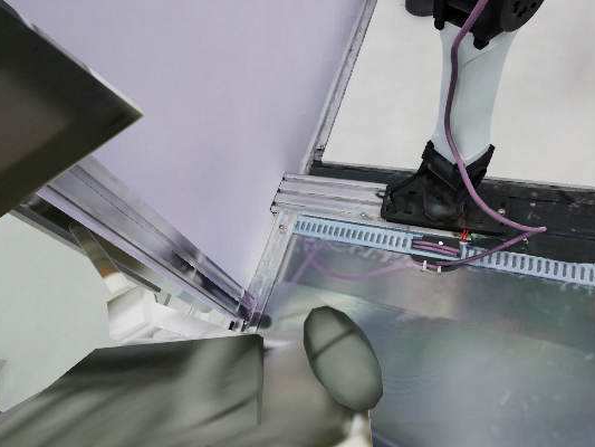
Q: How far does the spot at x=565, y=316 sit from the spot at x=544, y=336? Answer in centimetres.
A: 4.3
Q: Estimate the true distance between the spot at x=415, y=163 and the spot at x=11, y=389. Answer in centimetres.
A: 87.8
Q: Which of these two is further from the camera: the spot at x=544, y=336, the spot at x=326, y=139?
A: spot at x=326, y=139
Q: How far from the camera would you say the spot at x=399, y=145 is? Answer in centimetres.
A: 77.8
